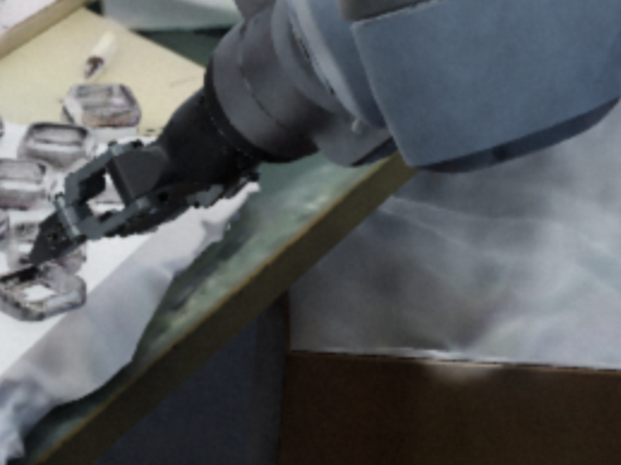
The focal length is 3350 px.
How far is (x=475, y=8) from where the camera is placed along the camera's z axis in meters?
1.185

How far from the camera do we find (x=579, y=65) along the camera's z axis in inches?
47.07

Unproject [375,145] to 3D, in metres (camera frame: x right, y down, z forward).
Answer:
(0.031, -0.042, 1.599)

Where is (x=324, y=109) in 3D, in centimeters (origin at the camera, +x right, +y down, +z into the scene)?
(0.7, -5.9, 160.5)

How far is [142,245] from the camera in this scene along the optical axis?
192.2 centimetres

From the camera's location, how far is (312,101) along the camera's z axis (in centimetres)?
160.3

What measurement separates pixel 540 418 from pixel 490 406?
0.116 feet

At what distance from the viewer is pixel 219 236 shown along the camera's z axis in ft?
6.508

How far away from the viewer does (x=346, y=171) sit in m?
2.137

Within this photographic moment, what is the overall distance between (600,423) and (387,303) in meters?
0.202

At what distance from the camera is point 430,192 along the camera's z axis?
8.659 ft

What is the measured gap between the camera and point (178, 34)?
7.655 ft

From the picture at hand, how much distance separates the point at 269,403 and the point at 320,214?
1.291 feet

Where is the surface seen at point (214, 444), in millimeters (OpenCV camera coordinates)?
(-96, 213, 3354)

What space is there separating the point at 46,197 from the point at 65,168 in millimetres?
51

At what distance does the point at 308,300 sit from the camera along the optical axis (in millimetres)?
2322
